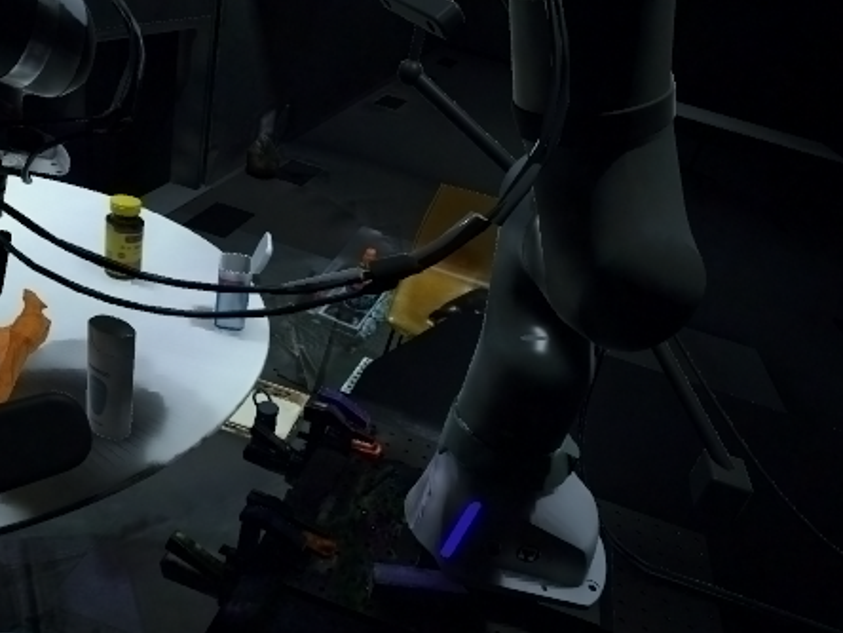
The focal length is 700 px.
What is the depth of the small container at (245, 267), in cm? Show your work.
Real span: about 7.3 cm
Edges: (218, 276), (271, 252)
Span in the image = sqrt((271 - 218)^2 + (276 - 252)^2) = 58 px
Depth = focal length * real span / span in the image = 700 * 7.3 / 58 = 88.1 cm
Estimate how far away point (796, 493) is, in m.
1.042
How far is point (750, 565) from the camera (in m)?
0.882
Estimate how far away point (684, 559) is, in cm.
84.3
